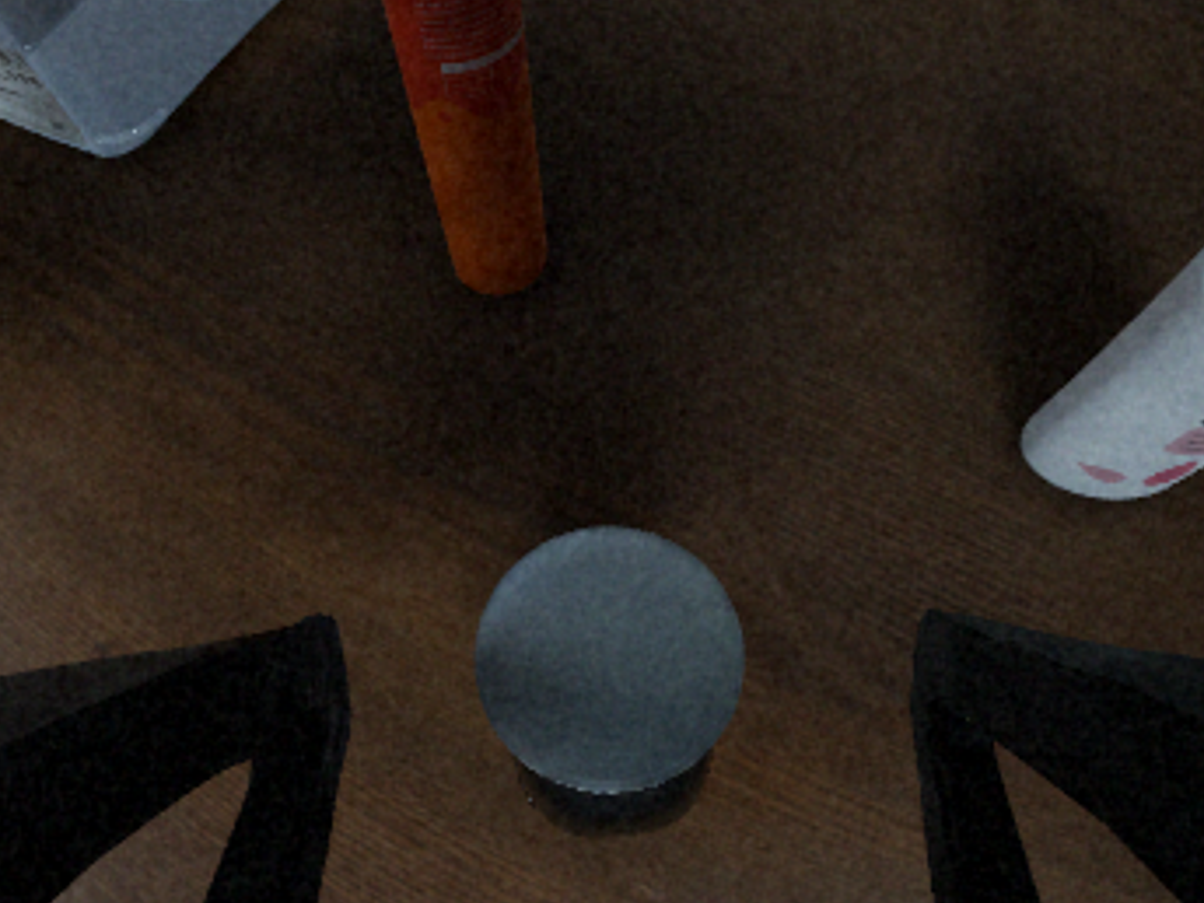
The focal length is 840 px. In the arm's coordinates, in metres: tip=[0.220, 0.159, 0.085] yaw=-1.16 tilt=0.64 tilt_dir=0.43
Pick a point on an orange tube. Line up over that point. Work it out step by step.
Orange tube: pixel (495, 166)
Spot straight below the gripper: (618, 706)
Offset right in the picture ≈ -0.026 m
Offset up in the picture ≈ 0.117 m
Picture right, in the arm's axes = (cos(yaw), sin(yaw)) = (cos(-1.16), sin(-1.16)) = (0.399, -0.917)
Picture up, in the arm's axes = (-sin(yaw), cos(yaw)) = (0.917, 0.399)
Move = offset right * picture right + offset up * picture up = -0.026 * (0.399, -0.917) + 0.117 * (0.917, 0.399) = (0.097, 0.071) m
Goal = tip + move = (0.220, 0.159) + (0.097, 0.071) = (0.317, 0.230) m
Length of the move = sqrt(0.097^2 + 0.071^2) = 0.120 m
Lined up already (within 0.02 m)? 0.120 >= 0.02, so no
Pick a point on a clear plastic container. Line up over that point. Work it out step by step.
Clear plastic container: pixel (99, 22)
Spot straight below the gripper: (618, 706)
Offset right in the picture ≈ -0.159 m
Offset up in the picture ≈ 0.190 m
Picture right, in the arm's axes = (cos(yaw), sin(yaw)) = (cos(-1.16), sin(-1.16)) = (0.399, -0.917)
Picture up, in the arm's axes = (-sin(yaw), cos(yaw)) = (0.917, 0.399)
Move = offset right * picture right + offset up * picture up = -0.159 * (0.399, -0.917) + 0.190 * (0.917, 0.399) = (0.111, 0.222) m
Goal = tip + move = (0.220, 0.159) + (0.111, 0.222) = (0.331, 0.381) m
Length of the move = sqrt(0.111^2 + 0.222^2) = 0.248 m
Lined up already (within 0.02 m)? 0.248 >= 0.02, so no
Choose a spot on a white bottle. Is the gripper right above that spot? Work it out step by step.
White bottle: pixel (1121, 404)
Spot straight below the gripper: (618, 706)
Offset right in the picture ≈ 0.116 m
Offset up in the picture ≈ 0.062 m
Picture right, in the arm's axes = (cos(yaw), sin(yaw)) = (cos(-1.16), sin(-1.16)) = (0.399, -0.917)
Picture up, in the arm's axes = (-sin(yaw), cos(yaw)) = (0.917, 0.399)
Move = offset right * picture right + offset up * picture up = 0.116 * (0.399, -0.917) + 0.062 * (0.917, 0.399) = (0.103, -0.082) m
Goal = tip + move = (0.220, 0.159) + (0.103, -0.082) = (0.323, 0.077) m
Length of the move = sqrt(0.103^2 + (-0.082)^2) = 0.132 m
Lined up (within 0.02 m)? 0.132 >= 0.02, so no
